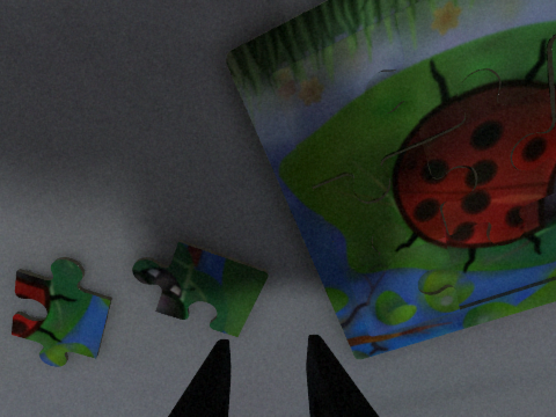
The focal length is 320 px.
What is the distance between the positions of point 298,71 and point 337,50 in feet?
0.044

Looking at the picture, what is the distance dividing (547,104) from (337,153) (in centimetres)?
7.0

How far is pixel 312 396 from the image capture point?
8.2 cm

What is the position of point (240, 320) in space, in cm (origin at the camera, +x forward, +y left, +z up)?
(14.9, 1.8, -5.3)

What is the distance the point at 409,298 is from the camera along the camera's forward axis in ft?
0.469

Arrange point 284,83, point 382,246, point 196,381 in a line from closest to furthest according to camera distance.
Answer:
point 196,381 < point 284,83 < point 382,246

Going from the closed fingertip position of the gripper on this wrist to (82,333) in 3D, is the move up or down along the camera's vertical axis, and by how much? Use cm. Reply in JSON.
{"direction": "down", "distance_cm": 1.9}

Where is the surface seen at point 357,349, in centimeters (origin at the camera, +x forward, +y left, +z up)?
(15.6, -3.9, -6.9)

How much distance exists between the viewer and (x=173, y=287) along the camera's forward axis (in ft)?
0.460

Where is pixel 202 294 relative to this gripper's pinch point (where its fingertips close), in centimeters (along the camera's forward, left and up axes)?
(4.9, 3.2, 0.3)

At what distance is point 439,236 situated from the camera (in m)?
0.130

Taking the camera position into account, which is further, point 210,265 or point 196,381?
point 210,265

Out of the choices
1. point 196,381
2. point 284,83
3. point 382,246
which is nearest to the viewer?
point 196,381

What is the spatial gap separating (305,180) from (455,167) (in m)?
0.055

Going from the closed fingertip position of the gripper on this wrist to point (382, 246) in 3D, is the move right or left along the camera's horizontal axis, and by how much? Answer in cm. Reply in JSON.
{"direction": "right", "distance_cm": 4.6}

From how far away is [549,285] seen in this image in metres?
0.142

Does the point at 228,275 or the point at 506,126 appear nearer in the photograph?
the point at 506,126

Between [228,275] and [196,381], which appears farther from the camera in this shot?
[228,275]

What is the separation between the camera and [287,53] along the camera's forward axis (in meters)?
0.099

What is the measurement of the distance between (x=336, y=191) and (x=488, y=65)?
6.2 cm

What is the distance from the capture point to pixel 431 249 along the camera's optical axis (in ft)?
0.433

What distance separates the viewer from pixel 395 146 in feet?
0.371

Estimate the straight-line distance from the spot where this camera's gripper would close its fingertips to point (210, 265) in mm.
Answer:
53

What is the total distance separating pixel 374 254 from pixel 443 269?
33mm

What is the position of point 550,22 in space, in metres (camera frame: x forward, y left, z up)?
(0.098, -0.082, 0.056)

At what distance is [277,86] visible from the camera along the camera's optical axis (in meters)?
0.103

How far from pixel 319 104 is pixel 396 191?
44mm
